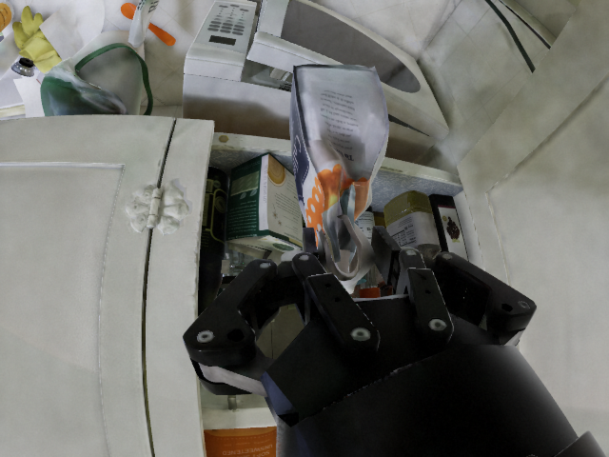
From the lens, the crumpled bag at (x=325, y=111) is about 176 millimetres away.
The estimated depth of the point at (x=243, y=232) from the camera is 289 millimetres.
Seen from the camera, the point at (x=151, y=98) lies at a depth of 505 millimetres.
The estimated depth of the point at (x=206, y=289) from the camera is 284 millimetres.
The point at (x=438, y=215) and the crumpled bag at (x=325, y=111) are 334 millimetres apart.
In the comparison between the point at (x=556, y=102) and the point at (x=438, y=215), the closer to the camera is the point at (x=556, y=102).
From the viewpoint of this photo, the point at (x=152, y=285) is 205 millimetres away.
